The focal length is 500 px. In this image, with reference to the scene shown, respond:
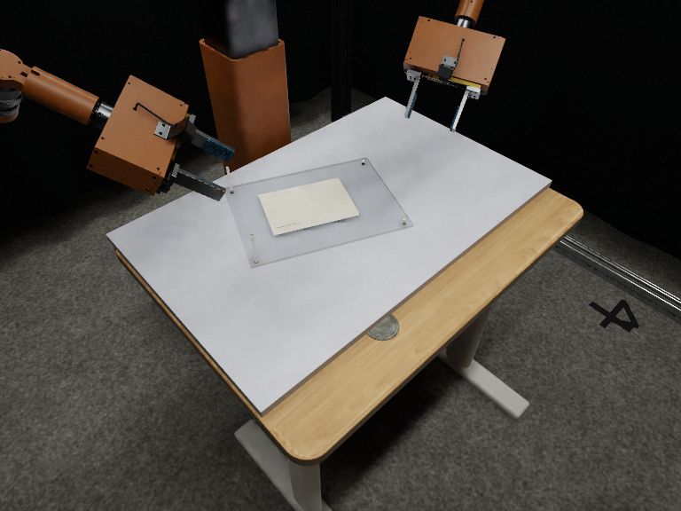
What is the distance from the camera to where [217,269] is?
0.912m

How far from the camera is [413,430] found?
1.422m

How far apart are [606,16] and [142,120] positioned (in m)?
1.424

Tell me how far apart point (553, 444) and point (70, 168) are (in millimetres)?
1819

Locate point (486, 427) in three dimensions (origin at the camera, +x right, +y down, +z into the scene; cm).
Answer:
(41.9, 49.3, 143.1)

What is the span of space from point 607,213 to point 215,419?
150.2cm

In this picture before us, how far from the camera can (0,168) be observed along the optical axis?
1607 millimetres

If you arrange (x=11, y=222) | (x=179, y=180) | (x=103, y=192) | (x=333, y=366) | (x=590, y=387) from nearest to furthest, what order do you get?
(x=179, y=180) < (x=333, y=366) < (x=590, y=387) < (x=11, y=222) < (x=103, y=192)

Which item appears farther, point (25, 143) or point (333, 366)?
point (25, 143)

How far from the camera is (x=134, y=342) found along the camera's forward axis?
1.617 meters

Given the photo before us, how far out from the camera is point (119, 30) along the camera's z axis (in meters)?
1.638

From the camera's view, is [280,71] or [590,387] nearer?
[280,71]

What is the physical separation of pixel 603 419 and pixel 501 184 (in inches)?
32.91

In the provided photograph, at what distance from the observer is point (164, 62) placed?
1.779 m

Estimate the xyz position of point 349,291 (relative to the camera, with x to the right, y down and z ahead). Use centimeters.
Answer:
(1.6, 6.3, 87.9)

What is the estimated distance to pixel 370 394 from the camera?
2.495 feet

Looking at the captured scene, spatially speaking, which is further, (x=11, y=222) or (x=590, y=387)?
(x=11, y=222)

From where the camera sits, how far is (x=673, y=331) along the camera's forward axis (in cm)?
167.0

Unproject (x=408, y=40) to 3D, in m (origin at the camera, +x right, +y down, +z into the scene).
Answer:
(0.281, -0.889, 2.060)

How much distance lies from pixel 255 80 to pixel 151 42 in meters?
0.863

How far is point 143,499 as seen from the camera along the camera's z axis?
128.6cm

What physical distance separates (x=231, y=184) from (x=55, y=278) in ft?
3.707

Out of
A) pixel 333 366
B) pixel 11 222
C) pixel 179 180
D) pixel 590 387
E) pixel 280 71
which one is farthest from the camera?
pixel 11 222
